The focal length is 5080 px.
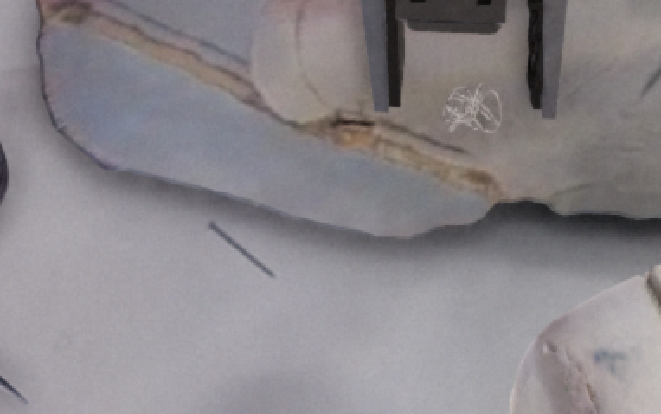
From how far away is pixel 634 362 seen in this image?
1059 mm

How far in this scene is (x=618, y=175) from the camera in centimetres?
136.0

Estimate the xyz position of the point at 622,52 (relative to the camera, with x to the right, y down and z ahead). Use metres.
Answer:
(0.079, -0.042, 1.373)

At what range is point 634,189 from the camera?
1.360 m

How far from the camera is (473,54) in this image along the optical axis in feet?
4.507

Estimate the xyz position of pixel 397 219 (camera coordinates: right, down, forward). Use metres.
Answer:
(0.018, 0.003, 1.361)

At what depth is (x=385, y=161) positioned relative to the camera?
1.362 metres

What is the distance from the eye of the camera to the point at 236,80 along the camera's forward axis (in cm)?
137.5

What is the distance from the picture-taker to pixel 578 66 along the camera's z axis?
4.499ft

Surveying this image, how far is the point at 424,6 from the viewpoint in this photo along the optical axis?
4.048 feet

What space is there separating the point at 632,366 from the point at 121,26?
35.5 centimetres

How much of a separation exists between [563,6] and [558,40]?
0.047ft

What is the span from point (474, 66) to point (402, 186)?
0.131 ft

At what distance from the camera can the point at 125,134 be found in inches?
54.03

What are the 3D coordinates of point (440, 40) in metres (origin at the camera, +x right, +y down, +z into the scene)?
(0.030, -0.045, 1.376)
